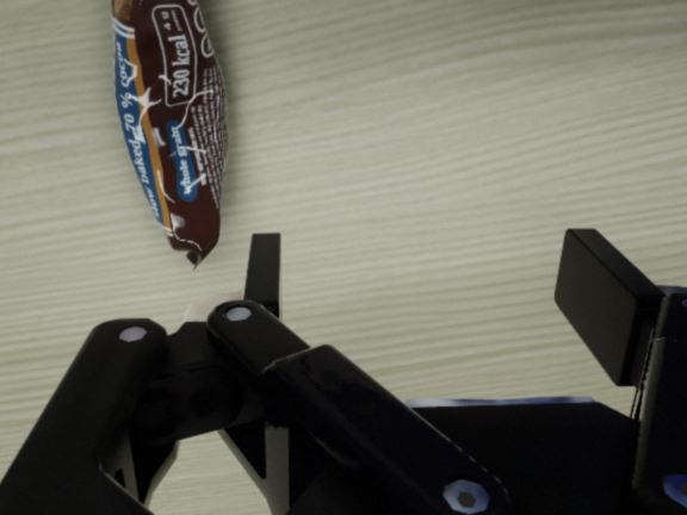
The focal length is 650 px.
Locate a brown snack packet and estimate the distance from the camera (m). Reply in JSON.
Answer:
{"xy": [179, 157], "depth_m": 0.242}

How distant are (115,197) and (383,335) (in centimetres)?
13.5

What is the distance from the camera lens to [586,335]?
153 millimetres

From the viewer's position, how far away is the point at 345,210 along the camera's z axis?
27.5 cm

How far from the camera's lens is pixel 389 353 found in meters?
0.31

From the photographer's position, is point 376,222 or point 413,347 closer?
point 376,222

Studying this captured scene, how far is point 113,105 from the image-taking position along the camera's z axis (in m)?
0.25

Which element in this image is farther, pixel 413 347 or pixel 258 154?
pixel 413 347

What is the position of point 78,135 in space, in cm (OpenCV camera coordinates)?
(-10.7, -4.9, 25.5)

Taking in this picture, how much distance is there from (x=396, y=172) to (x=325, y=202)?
3.2 cm

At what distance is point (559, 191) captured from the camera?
0.28 metres

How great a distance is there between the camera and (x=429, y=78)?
0.25 metres

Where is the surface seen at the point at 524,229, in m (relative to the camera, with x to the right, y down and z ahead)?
(0.077, -0.012, 0.284)

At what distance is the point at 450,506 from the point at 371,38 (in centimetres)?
20.5

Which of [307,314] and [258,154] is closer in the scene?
[258,154]

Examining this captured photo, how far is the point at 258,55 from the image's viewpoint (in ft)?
0.81

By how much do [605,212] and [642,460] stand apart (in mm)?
219

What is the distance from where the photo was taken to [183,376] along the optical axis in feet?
0.36
